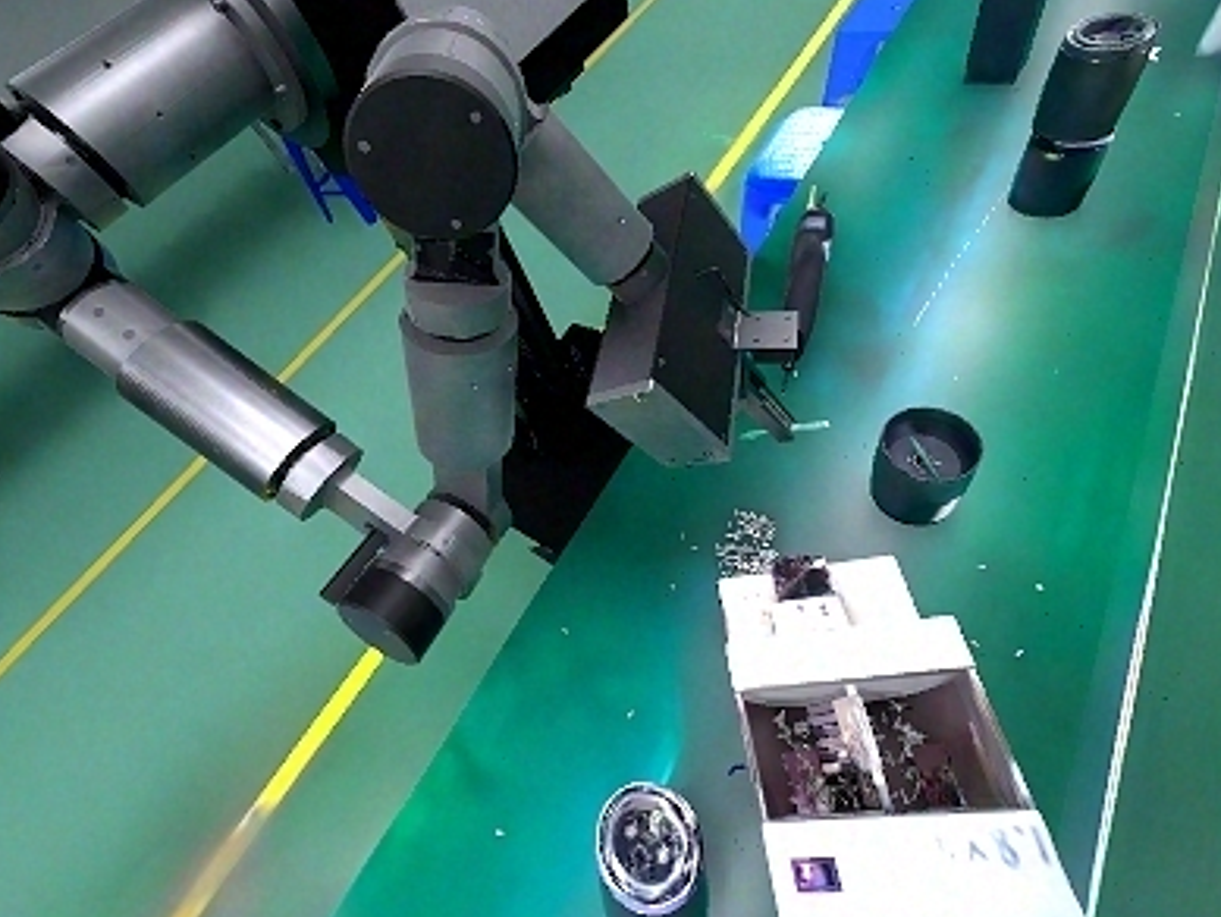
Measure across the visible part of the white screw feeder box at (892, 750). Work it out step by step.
True span ≈ 13.2 cm
Edges: (753, 779), (1000, 729)
Apparent span = √((1000 - 753)² + (779 - 729)²) = 252 px
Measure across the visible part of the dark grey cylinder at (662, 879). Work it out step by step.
True span ≈ 6.5 cm
Edges: (599, 890), (705, 872)
Apparent span = √((705 - 599)² + (890 - 872)²) = 108 px
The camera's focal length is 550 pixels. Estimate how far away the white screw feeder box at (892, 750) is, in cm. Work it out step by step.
Depth = focal length × true span / apparent span = 550 × 13.2 / 252 = 28.8 cm
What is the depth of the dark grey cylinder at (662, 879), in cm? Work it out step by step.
Depth = focal length × true span / apparent span = 550 × 6.5 / 108 = 33.1 cm
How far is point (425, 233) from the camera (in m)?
0.19
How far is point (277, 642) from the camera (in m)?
1.49
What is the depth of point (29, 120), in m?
0.29
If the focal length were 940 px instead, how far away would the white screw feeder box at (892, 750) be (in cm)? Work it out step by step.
Depth = focal length × true span / apparent span = 940 × 13.2 / 252 = 49.2 cm
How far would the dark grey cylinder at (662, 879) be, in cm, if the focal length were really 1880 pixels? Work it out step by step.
Depth = focal length × true span / apparent span = 1880 × 6.5 / 108 = 113.1 cm
